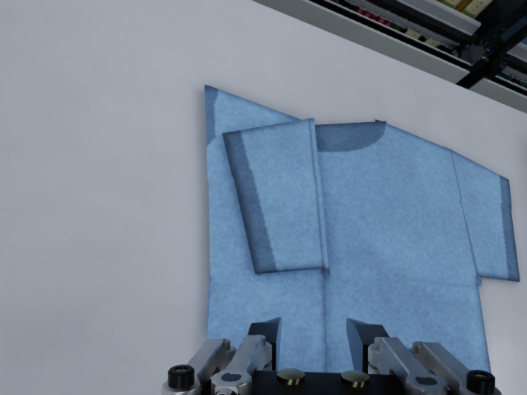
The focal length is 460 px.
Is the fingertip distance to the surface at (79,85) shorter than 11 cm?
A: No
B: Yes

A

What about the surface at (196,242), within 5 cm of the jaw tips?
A: Yes
B: No

B

Looking through the gripper camera, what's the vertical distance between the gripper's aim line and the surface at (7,91)?
A: up 13.1 cm
B: down 13.1 cm

A

what's the side-to-side gap from the fingers to the surface at (7,91)
A: left 19.7 cm
B: right 19.7 cm

A

Along the approach direction, how far must the gripper still advance to reach the surface at (7,91)?
A: 3.7 cm
B: 6.7 cm

B

